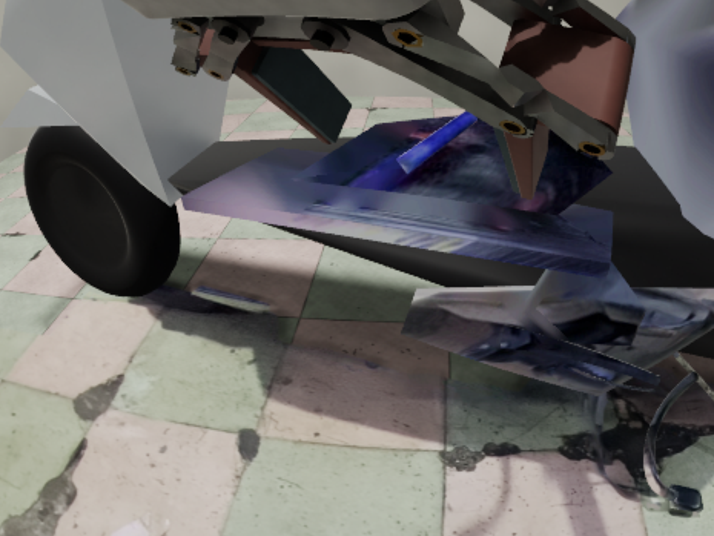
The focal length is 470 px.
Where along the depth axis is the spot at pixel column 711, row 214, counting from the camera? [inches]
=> It's roughly 15.9 in from the lens.
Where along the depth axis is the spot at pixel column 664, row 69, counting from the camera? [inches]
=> It's roughly 15.7 in from the lens.
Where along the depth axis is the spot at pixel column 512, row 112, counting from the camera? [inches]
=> It's roughly 3.6 in from the lens.
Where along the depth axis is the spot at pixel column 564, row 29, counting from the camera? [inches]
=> It's roughly 3.5 in from the lens.
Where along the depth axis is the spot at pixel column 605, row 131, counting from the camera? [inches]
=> It's roughly 3.3 in from the lens.
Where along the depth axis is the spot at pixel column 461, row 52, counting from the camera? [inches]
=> It's roughly 3.0 in from the lens.
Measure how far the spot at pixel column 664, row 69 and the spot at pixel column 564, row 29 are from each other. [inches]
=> My estimate is 17.7 in.
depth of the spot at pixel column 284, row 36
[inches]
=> Its depth is about 4.1 in.
